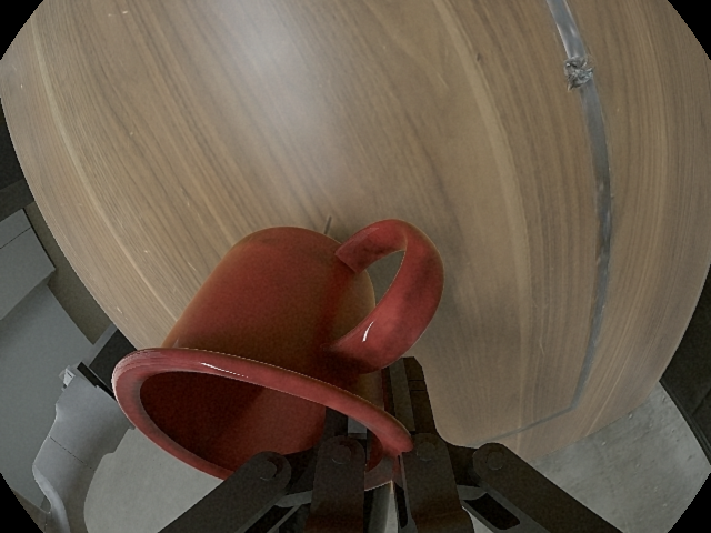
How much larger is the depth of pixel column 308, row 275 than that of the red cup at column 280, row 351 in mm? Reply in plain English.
The depth of pixel column 308, row 275 exceeds that of the red cup at column 280, row 351 by 28 millimetres.

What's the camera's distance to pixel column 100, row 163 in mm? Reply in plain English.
From where the picture was taken, pixel column 100, row 163 is about 144 millimetres away.

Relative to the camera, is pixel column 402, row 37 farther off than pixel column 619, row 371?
No

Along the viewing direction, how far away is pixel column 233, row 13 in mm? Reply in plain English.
The distance between the lens and pixel column 233, row 13 is 102 millimetres.

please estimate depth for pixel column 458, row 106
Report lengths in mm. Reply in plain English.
The camera's distance to pixel column 458, row 106 comes out to 129 millimetres.

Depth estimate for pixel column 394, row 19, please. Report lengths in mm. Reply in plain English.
The camera sees pixel column 394, row 19 at a depth of 106 millimetres.

